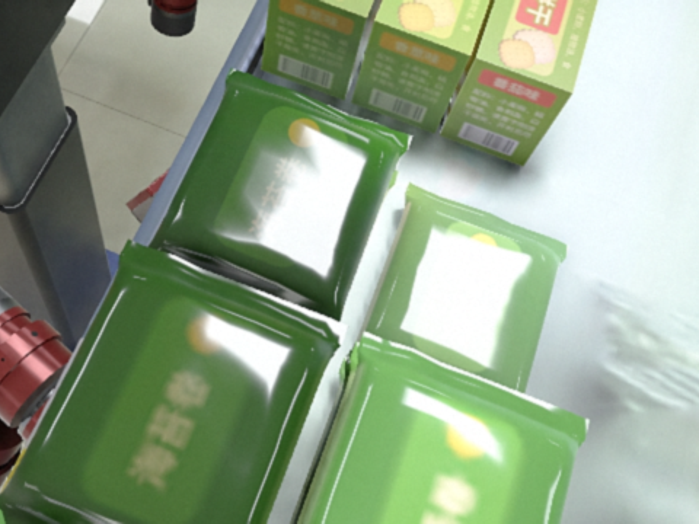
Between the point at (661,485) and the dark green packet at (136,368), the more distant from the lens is the point at (661,485).
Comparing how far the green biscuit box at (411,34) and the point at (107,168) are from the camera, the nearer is the green biscuit box at (411,34).
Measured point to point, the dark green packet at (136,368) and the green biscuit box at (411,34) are 0.20 m apart.
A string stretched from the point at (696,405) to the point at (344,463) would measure 0.21 m.
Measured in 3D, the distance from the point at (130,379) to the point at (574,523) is 0.21 m.
